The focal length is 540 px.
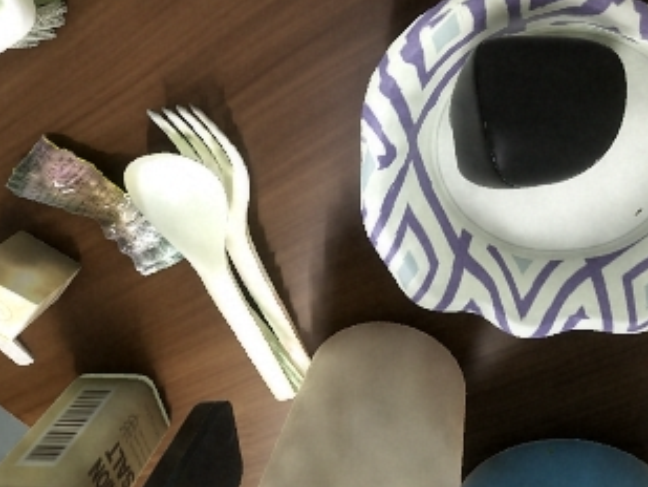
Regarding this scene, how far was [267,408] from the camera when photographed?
323 mm

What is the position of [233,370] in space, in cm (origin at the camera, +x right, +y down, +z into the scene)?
(-4.2, 6.5, 31.3)

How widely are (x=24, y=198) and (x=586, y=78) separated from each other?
250 mm

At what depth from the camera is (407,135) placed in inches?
7.49

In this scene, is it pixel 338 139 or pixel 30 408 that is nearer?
pixel 338 139

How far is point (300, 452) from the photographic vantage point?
212mm

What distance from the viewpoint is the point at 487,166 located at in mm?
157

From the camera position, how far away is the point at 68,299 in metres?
0.313

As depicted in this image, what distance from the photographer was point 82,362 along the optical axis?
337 mm

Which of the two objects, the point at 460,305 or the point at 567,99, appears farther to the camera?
the point at 460,305

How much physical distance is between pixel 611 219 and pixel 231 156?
160 millimetres

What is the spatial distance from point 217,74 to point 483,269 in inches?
5.14

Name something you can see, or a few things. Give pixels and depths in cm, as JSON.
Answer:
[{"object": "spoon", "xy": [193, 196], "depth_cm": 24.9}]

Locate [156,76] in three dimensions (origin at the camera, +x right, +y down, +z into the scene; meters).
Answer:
(-0.062, -0.067, 0.230)

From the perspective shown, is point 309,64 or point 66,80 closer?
point 309,64

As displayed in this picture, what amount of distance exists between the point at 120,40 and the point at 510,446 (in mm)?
269

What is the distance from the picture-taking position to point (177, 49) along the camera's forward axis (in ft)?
0.726

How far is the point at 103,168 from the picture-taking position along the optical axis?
0.860ft
